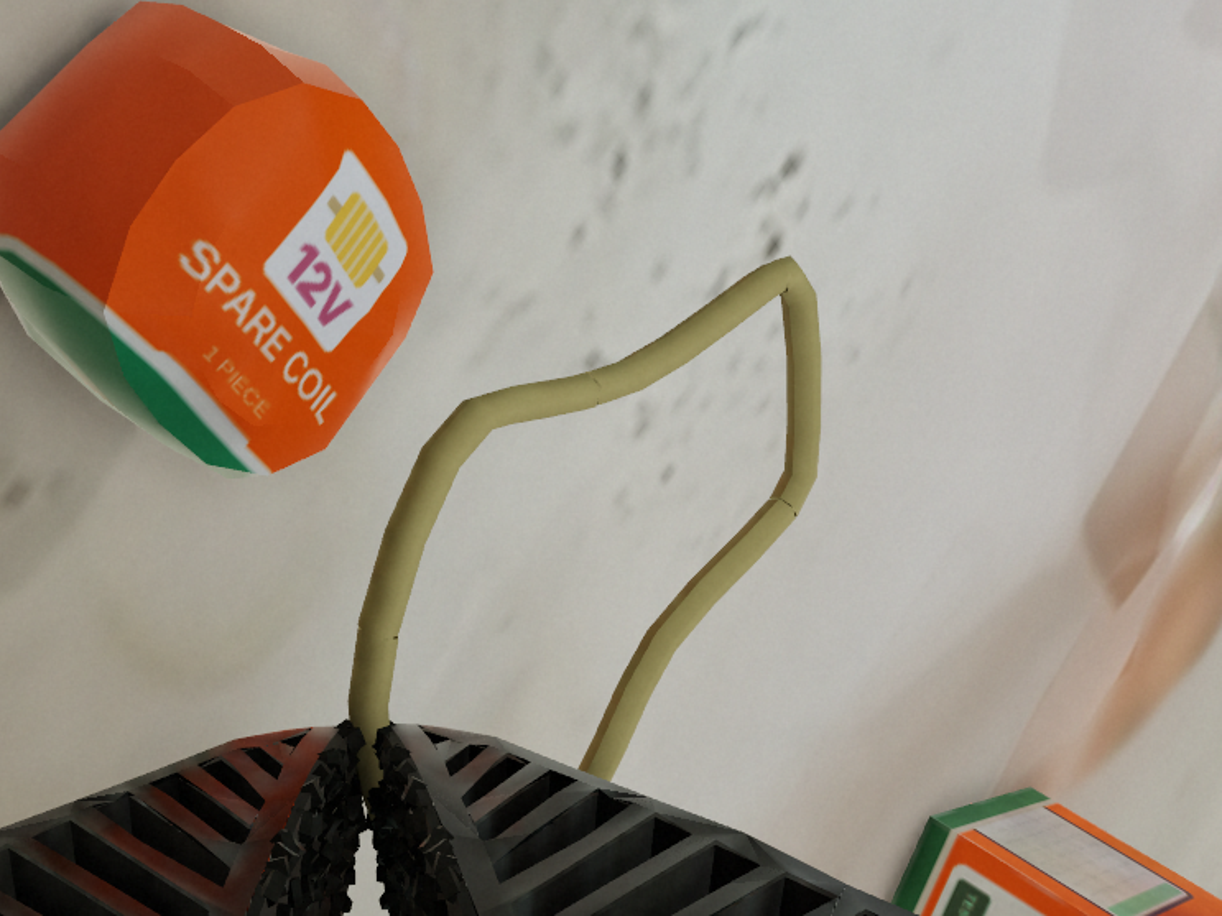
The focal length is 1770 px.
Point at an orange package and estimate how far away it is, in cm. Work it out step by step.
Pixel: (278, 265)
Edges: (47, 84), (376, 379)
Apparent size = √((376 − 47)² + (379 − 84)²) = 442 px
True size ≈ 3.5 cm
Depth = focal length × true size / apparent size = 1770 × 3.5 / 442 = 14.0 cm
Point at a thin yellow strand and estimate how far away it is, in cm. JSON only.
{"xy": [413, 508], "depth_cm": 8.9}
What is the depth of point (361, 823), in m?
0.097
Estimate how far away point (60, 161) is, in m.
0.133
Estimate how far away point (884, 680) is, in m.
0.313
